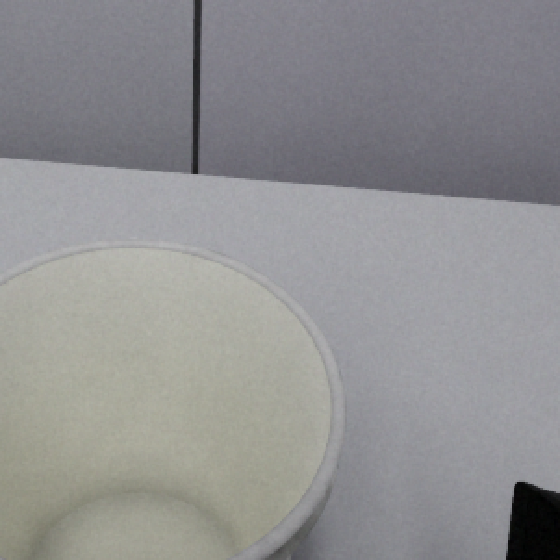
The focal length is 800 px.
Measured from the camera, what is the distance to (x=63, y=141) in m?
0.37

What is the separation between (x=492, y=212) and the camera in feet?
1.06

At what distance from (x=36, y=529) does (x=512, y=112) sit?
10.71 inches

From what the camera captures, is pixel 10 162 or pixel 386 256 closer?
pixel 386 256

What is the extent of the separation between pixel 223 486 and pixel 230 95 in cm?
21.5

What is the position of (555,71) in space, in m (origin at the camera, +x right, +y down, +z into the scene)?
(0.118, -0.090, 0.350)

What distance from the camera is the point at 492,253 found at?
1.003 ft

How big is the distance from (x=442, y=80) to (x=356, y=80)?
0.04m

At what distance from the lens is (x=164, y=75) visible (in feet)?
1.16

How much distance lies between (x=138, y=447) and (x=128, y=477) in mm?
11

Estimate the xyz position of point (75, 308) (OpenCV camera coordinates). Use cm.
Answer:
(-4.2, 0.6, 16.3)

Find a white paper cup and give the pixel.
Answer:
[132,483]

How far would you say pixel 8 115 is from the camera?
36.1 cm

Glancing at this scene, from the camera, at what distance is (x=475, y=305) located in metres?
0.28

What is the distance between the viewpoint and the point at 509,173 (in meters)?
0.39

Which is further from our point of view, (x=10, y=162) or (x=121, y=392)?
(x=10, y=162)

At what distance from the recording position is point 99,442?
19.1 centimetres
